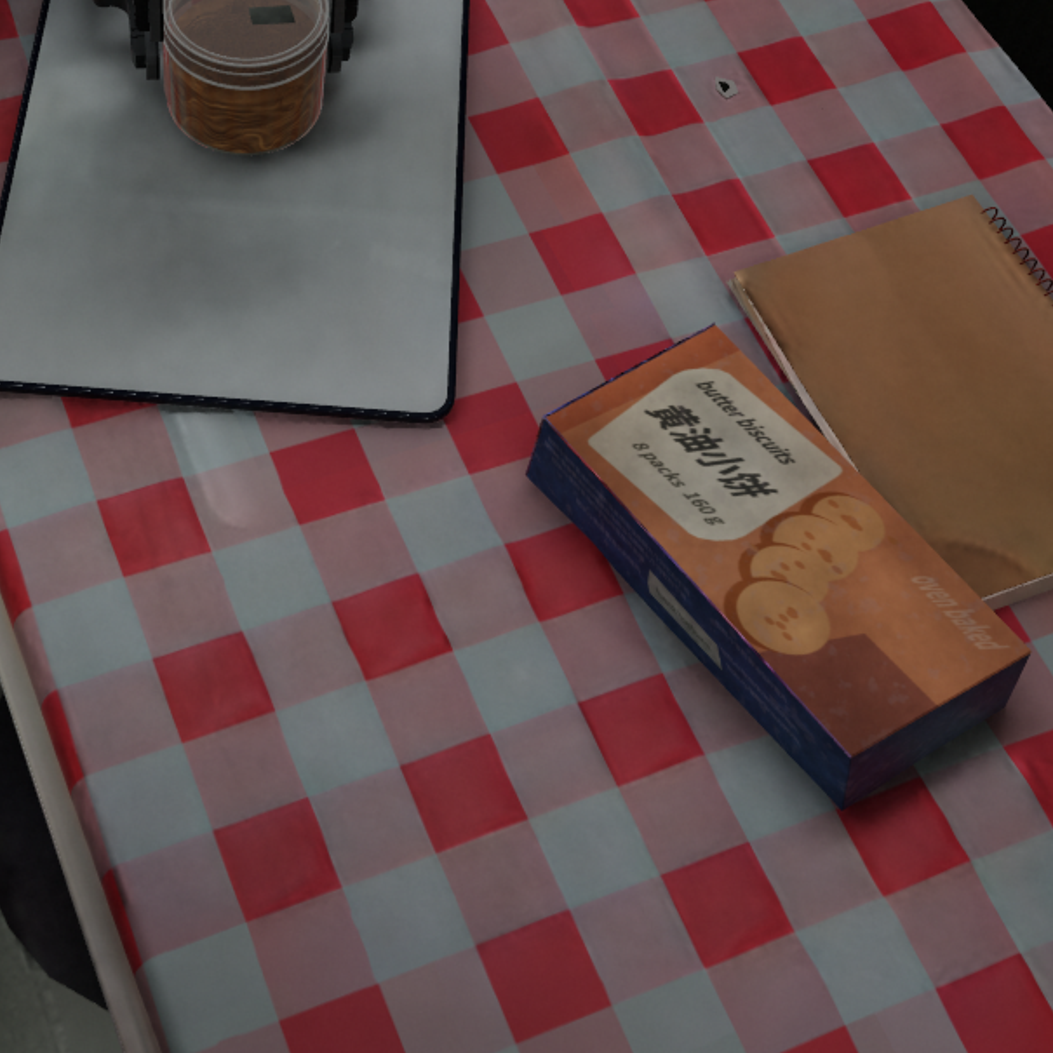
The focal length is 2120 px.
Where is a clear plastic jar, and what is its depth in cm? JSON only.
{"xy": [244, 115], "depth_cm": 105.0}
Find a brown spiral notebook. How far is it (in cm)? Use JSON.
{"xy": [965, 402], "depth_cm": 102.0}
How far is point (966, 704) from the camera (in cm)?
89.4
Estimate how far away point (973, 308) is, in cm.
105.6
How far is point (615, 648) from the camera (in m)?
0.932
